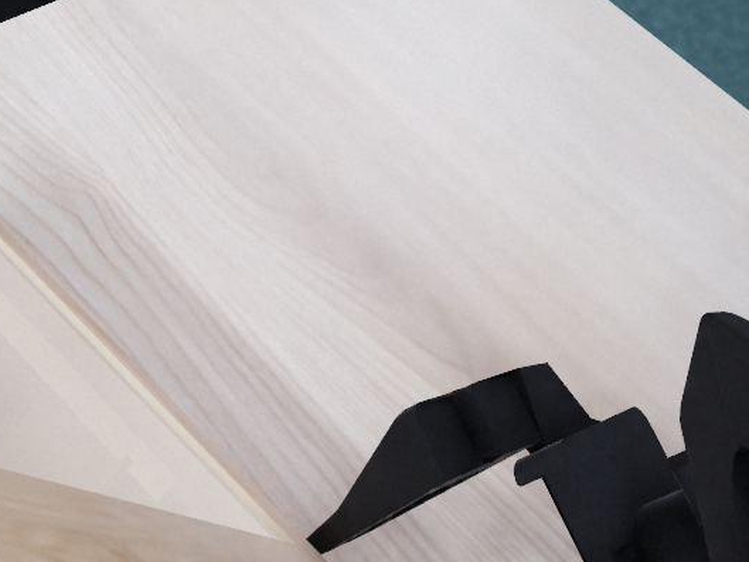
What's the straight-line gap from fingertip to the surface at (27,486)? 1.9in
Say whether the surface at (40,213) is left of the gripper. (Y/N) Y
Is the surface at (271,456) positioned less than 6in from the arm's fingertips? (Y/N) N
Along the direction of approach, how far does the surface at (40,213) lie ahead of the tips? 12.2in
